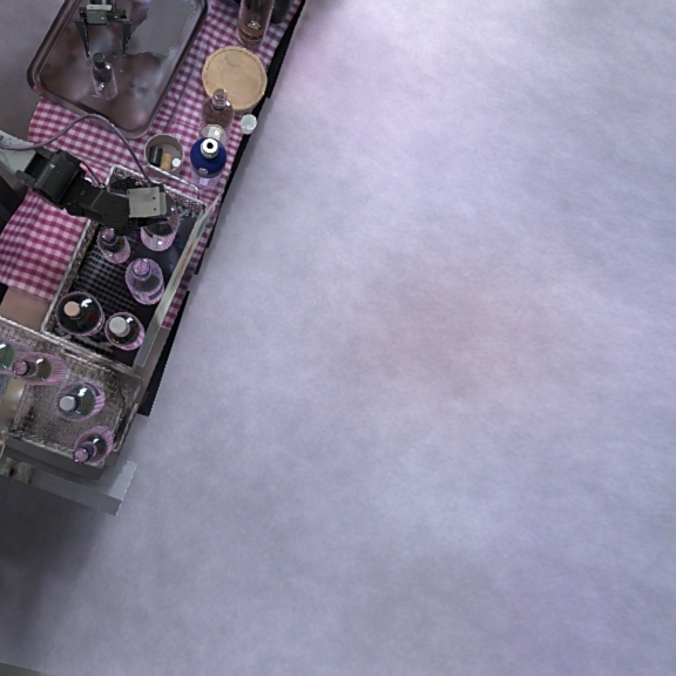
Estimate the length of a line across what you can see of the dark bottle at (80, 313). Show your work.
Real span ≈ 9.2 cm
Opposite edges: (56, 313), (103, 313)
Span in pixels = 103 - 56 = 47 px
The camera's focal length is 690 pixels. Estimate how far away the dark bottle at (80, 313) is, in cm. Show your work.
Depth = focal length * real span / span in pixels = 690 * 9.2 / 47 = 135.1 cm
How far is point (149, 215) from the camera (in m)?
1.244
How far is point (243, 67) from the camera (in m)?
1.672
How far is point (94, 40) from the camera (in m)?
1.649
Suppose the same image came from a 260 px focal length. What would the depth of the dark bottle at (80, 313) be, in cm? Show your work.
Depth = focal length * real span / span in pixels = 260 * 9.2 / 47 = 50.9 cm
